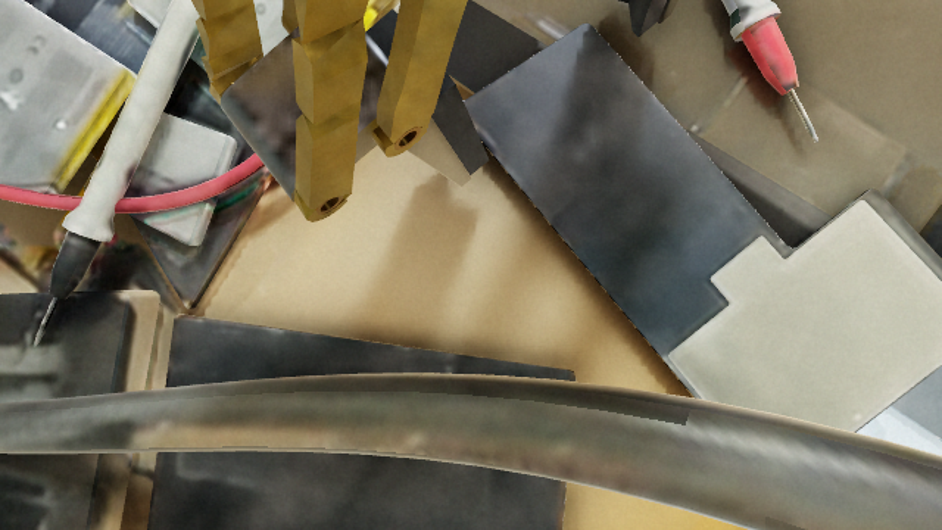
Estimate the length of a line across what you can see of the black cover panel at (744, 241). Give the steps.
Physical size ≈ 14.8 cm
Edges: (571, 32), (885, 410)
Size in pixels = √((885 - 571)² + (410 - 32)²) = 491 px
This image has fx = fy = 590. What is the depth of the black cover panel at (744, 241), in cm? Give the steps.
Depth = focal length × physical size / size in pixels = 590 × 14.8 / 491 = 17.8 cm
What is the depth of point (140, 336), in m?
0.201
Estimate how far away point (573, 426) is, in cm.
8.9
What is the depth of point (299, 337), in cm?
19.8
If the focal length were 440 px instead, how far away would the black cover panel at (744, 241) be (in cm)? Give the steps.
Depth = focal length × physical size / size in pixels = 440 × 14.8 / 491 = 13.3 cm
